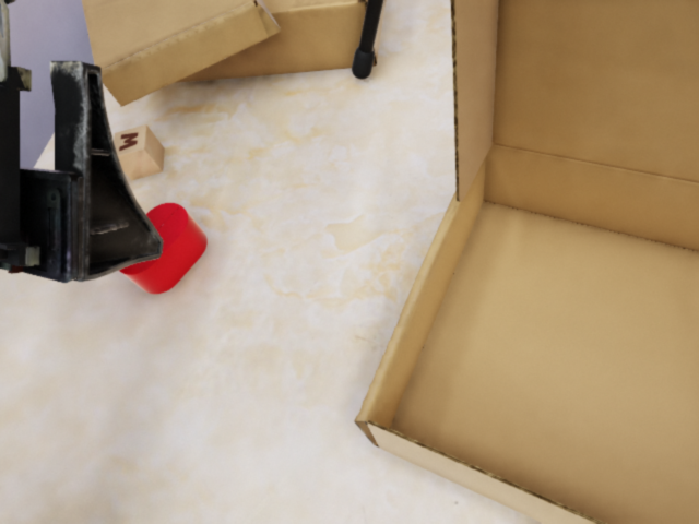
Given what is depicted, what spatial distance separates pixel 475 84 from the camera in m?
0.222

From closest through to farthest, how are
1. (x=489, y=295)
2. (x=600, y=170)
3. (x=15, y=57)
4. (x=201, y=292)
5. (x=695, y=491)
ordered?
(x=695, y=491), (x=600, y=170), (x=489, y=295), (x=201, y=292), (x=15, y=57)

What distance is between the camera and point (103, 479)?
30.7 cm

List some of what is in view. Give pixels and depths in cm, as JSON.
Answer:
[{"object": "black music stand", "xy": [363, 64], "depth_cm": 42.1}, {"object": "wooden letter cube", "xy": [147, 158], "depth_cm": 41.6}]

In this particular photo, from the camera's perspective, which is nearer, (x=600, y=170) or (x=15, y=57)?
(x=600, y=170)

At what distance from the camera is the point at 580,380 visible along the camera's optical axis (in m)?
0.278

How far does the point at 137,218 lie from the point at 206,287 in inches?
3.51

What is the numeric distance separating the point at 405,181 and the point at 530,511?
9.11 inches

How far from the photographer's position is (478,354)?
0.973ft

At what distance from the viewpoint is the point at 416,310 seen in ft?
0.857

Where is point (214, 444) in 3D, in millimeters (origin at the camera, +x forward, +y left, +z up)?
(304, 83, -113)

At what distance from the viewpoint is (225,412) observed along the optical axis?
1.026 ft

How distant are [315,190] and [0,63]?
0.717 ft

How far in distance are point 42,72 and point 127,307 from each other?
0.360 metres

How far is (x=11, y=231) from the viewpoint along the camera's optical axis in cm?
22.2

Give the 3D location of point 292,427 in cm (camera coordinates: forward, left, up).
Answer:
(30.0, 3.5, -10.1)

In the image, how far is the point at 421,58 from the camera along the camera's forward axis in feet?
1.440

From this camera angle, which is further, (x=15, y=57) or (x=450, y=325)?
(x=15, y=57)
